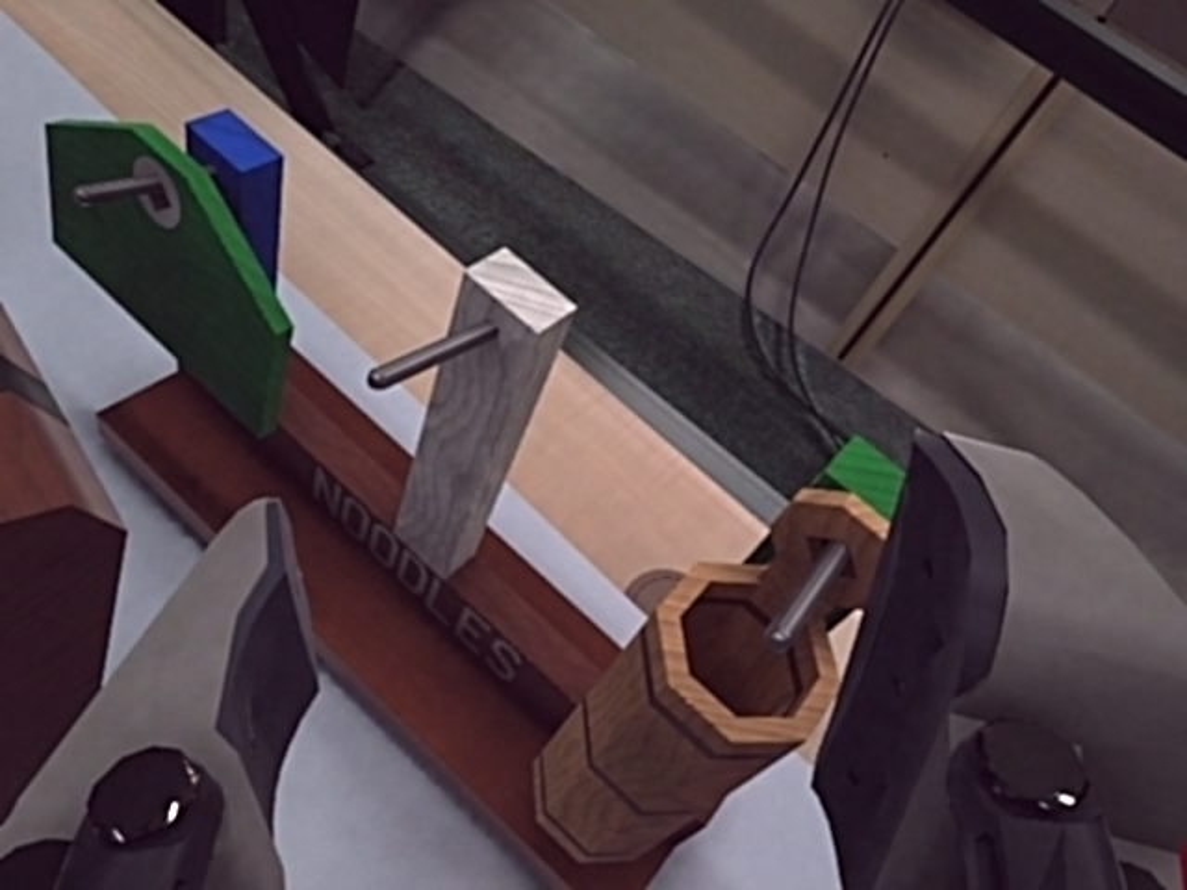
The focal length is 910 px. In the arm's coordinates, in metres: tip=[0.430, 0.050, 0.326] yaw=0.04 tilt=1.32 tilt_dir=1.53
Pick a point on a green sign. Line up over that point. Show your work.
Green sign: pixel (243, 349)
Going straight down, the gripper lands at: (374, 883)
Error right in the picture ≈ -0.070 m
Error up in the picture ≈ 0.125 m
Picture right, in the arm's axes = (cos(yaw), sin(yaw)) = (cos(0.04), sin(0.04)) = (0.999, 0.040)
Picture up, in the arm's axes = (-sin(yaw), cos(yaw)) = (-0.040, 0.999)
Move = error right × picture right + error up × picture up = -0.070 × (0.999, 0.040) + 0.125 × (-0.040, 0.999) = (-0.075, 0.122) m
New position = tip + move = (0.430, 0.050) + (-0.075, 0.122) = (0.355, 0.172) m
Length of the move = √((-0.075)² + 0.122²) = 0.143 m
Lined up already (within 0.02 m)? 0.143 ≥ 0.02, so no
